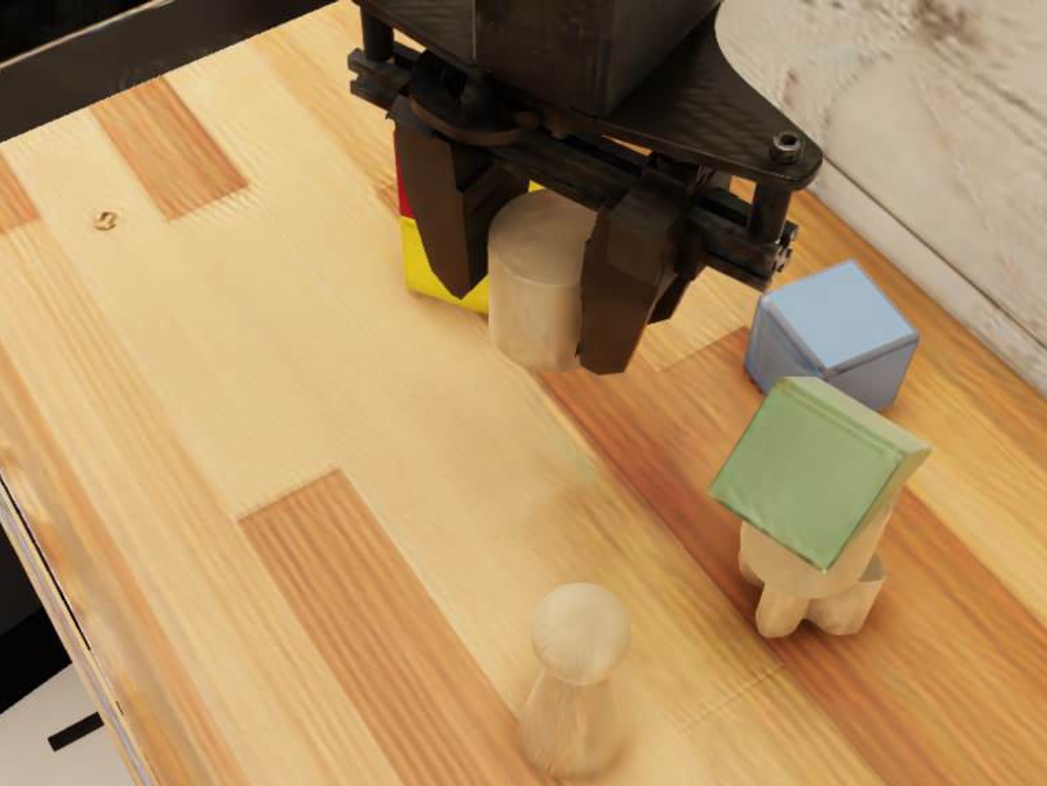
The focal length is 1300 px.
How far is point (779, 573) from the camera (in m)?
0.28
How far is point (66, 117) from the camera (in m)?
0.42
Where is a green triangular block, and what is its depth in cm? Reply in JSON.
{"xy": [808, 474], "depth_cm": 25.5}
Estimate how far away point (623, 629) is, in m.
0.25
